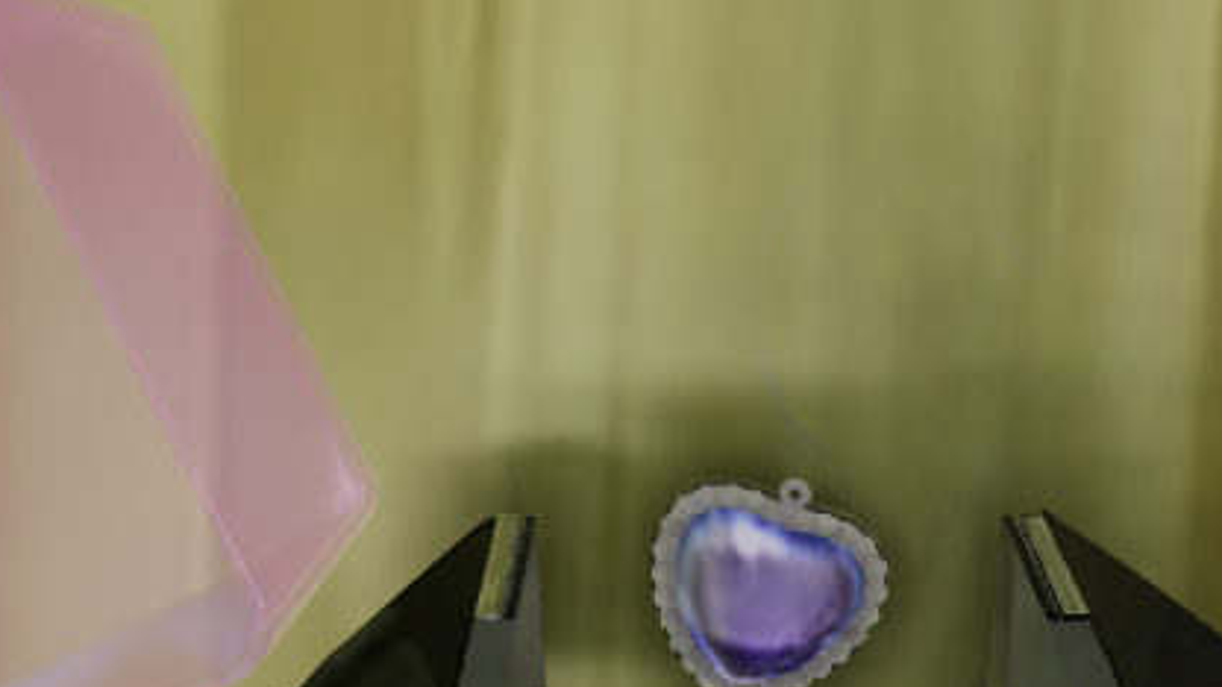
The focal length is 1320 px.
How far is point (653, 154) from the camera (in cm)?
18.5
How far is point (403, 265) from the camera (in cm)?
18.5
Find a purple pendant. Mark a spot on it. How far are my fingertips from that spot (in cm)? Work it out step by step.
Where the fingertips would meet: at (766, 592), depth: about 17.3 cm
Purple pendant: at (747, 594), depth: about 18.0 cm
Forward = object depth - fingertip depth = 18.0 - 17.3 = 0.7 cm
Right of the fingertips: about -0.2 cm
Down from the fingertips: about 0.3 cm
Distance = sqrt(forward^2 + right^2 + down^2) = sqrt(0.7^2 + (-0.2)^2 + 0.3^2) = 0.8 cm
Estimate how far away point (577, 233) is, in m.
0.18
